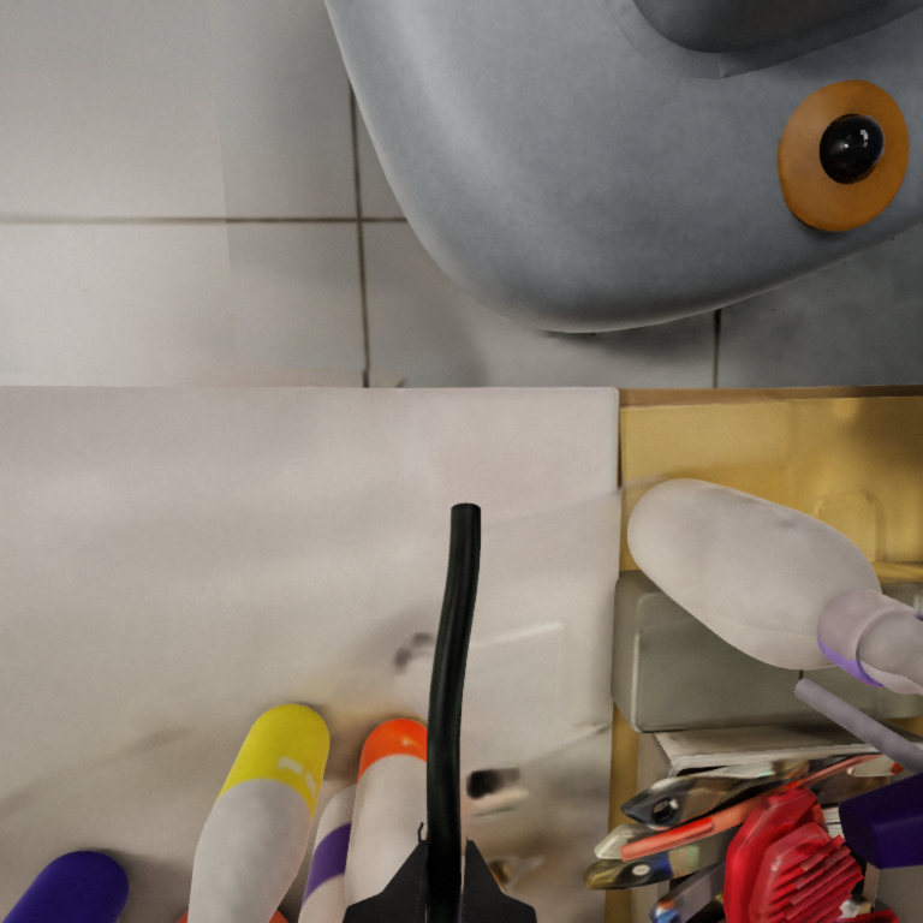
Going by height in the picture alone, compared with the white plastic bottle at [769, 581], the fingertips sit lower.
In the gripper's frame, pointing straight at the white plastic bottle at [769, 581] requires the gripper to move up.
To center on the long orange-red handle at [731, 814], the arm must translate right.
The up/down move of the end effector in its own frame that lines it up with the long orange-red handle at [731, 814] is 8 centimetres down.
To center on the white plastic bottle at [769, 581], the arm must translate right.
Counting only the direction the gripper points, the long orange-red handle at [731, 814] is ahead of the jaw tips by 18 centimetres.
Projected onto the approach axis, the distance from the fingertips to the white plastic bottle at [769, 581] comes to 8 centimetres.
